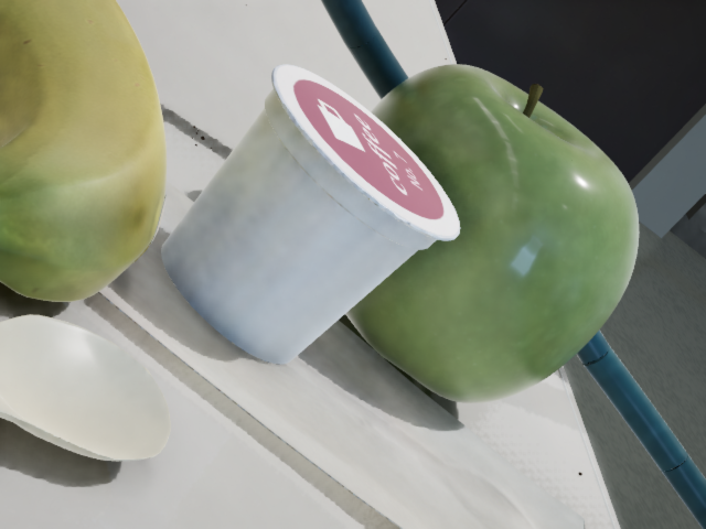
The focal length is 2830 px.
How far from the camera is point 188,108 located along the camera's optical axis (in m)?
0.675

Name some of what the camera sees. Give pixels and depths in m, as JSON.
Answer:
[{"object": "white spoon", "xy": [82, 395], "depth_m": 0.497}, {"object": "coffee pod", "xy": [269, 254], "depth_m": 0.563}, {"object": "blue cable", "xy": [630, 396], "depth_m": 0.731}]

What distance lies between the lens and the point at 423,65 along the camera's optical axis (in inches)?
34.41

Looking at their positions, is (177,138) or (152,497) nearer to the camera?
(152,497)

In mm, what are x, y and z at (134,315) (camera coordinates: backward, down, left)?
(-543, 10, 42)

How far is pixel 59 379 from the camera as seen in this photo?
0.495 metres

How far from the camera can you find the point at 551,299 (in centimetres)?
60.6

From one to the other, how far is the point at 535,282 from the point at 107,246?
12.3cm

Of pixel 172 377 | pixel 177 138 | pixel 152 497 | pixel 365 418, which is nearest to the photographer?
pixel 152 497

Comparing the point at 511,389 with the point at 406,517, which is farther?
the point at 511,389

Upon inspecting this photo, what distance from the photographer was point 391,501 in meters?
0.565

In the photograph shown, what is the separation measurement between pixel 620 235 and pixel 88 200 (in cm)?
14.9

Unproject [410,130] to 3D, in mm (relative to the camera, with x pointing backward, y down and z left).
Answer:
(-609, -29, -12)

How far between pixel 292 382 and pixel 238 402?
3.4cm

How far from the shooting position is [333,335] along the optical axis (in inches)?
24.31

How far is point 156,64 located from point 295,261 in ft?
0.443

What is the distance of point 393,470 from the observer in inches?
22.93

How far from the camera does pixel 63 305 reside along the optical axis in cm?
53.1
